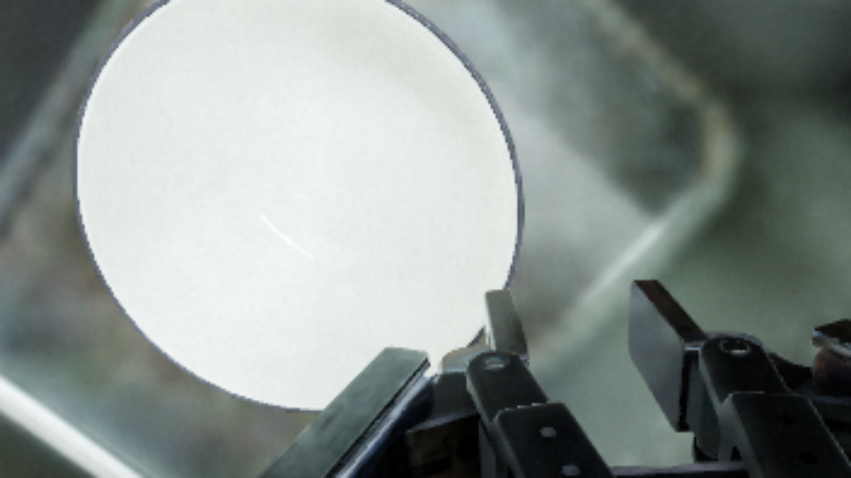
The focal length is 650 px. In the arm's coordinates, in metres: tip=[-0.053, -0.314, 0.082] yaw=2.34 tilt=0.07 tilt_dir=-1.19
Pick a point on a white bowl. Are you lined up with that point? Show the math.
White bowl: at (211, 218)
Spot straight below the gripper: (530, 195)
Offset right in the image ≈ -0.137 m
Offset up in the image ≈ 0.008 m, ignoring height (the point only appears below the landing spot because of the viewpoint)
Image right, in the arm's axes = (cos(yaw), sin(yaw)) = (cos(2.34), sin(2.34)) = (-0.696, 0.718)
Image up, in the arm's axes = (-sin(yaw), cos(yaw)) = (-0.718, -0.696)
Move = offset right × image right + offset up × image up = -0.137 × (-0.696, 0.718) + 0.008 × (-0.718, -0.696) = (0.090, -0.104) m
Target = tip + move = (-0.053, -0.314) + (0.090, -0.104) = (0.037, -0.418) m
Length of the move = √(0.090² + (-0.104)²) = 0.138 m
Lined up (within 0.02 m)? 0.138 ≥ 0.02, so no
